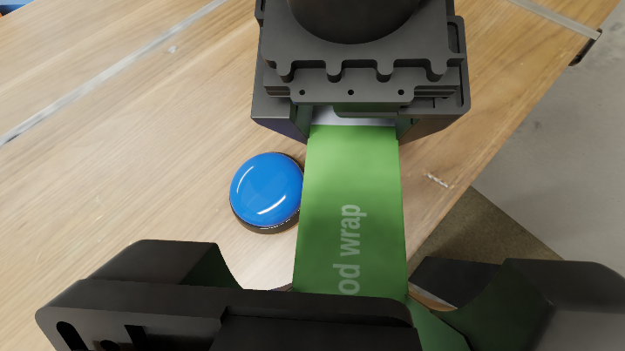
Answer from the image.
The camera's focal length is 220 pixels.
To face the blue button head-on, the hand should translate 84 mm left and 28 mm up.
Moving straight along its axis, the tool tip reaches the level of the blue button after 75 mm.
